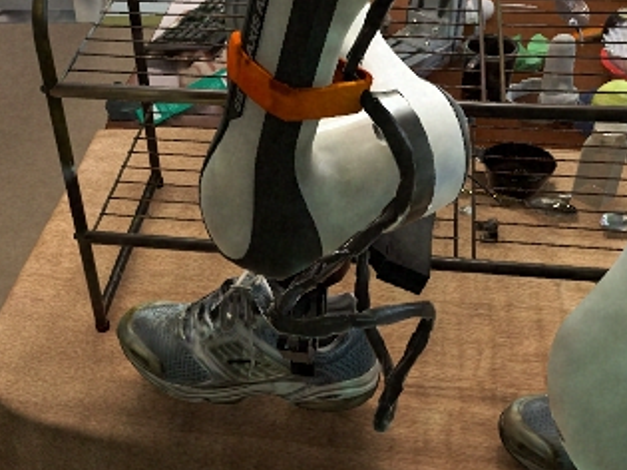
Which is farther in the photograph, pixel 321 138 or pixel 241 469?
pixel 241 469

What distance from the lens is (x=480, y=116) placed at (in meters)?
0.801

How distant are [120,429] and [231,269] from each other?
0.276 metres

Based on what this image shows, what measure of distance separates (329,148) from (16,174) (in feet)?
7.189

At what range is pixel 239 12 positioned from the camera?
1.176m

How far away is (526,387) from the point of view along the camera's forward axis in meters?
0.967

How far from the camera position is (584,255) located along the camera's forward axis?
1137mm

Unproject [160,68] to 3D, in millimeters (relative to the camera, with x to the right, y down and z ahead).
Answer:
(-258, -277, 1508)

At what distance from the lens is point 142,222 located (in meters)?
1.151

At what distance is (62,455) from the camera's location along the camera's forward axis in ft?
3.020

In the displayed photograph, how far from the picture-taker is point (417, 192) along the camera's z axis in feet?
1.918

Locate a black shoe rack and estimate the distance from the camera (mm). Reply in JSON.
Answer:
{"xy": [70, 176], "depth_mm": 883}

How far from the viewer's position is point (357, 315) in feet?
1.632

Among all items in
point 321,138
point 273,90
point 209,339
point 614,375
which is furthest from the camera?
point 209,339

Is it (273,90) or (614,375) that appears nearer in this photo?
(614,375)

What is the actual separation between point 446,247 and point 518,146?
20.6cm

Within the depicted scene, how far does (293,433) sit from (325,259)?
0.454m

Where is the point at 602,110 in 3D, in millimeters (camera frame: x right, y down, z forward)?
(233, -100, 790)
